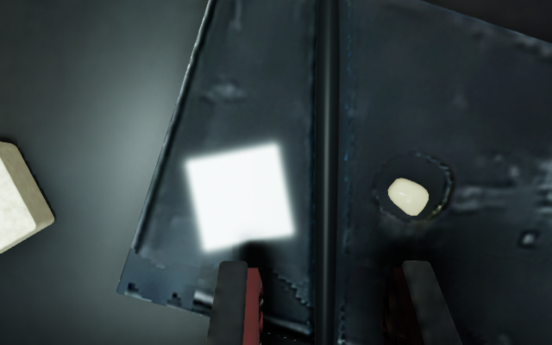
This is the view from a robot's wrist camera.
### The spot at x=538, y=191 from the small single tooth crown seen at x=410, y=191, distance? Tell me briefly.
Best guess: 31 millimeters.

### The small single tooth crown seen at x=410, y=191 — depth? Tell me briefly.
Looks like 114 millimeters.

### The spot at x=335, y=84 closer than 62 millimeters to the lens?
no

